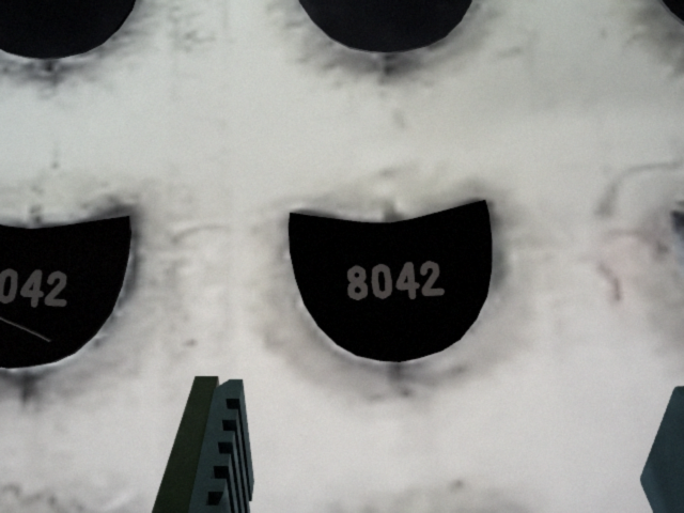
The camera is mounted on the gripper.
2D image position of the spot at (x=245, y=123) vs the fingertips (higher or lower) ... higher
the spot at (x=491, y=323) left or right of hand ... right
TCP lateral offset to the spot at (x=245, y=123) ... 4.4 centimetres left
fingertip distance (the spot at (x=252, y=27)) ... 13.4 centimetres
